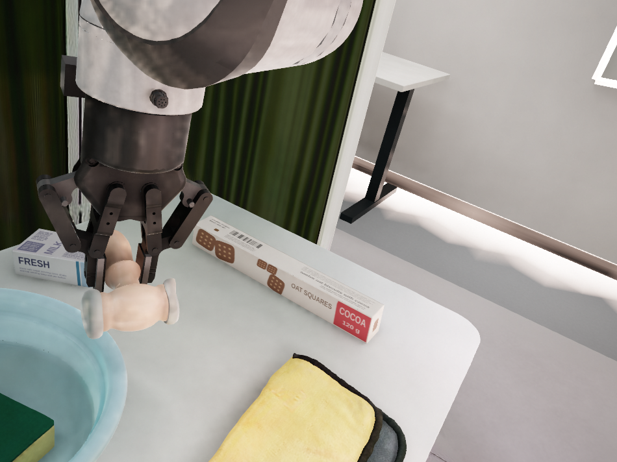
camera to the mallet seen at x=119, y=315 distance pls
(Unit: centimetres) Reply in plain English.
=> Around 40.0 cm.
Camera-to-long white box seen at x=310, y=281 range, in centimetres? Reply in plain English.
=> That's 71.5 cm.
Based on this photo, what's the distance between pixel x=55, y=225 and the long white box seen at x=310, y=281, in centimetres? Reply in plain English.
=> That's roughly 38.1 cm.
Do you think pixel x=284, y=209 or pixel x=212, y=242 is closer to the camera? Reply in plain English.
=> Closer: pixel x=212, y=242
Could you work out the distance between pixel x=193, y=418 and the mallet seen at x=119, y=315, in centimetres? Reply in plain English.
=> About 18.8 cm apart.
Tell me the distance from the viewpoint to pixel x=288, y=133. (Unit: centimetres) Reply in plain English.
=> It's 118.9 cm away.
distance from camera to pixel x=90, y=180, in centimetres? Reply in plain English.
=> That's 39.1 cm.
